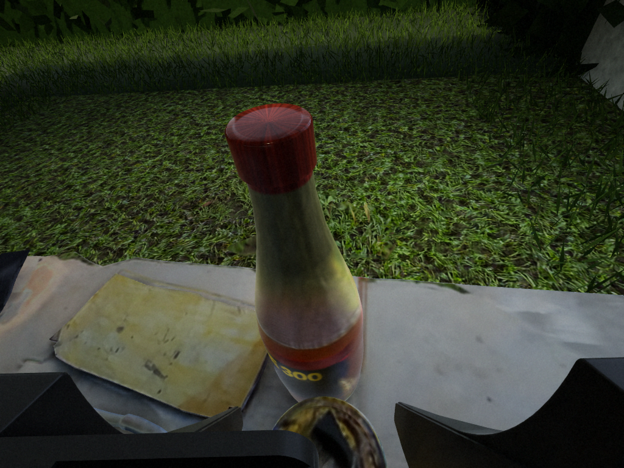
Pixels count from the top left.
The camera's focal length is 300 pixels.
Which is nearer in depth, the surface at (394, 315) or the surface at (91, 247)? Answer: the surface at (394, 315)
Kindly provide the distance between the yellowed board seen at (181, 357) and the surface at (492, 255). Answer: 1296mm
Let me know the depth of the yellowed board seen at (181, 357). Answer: 255mm
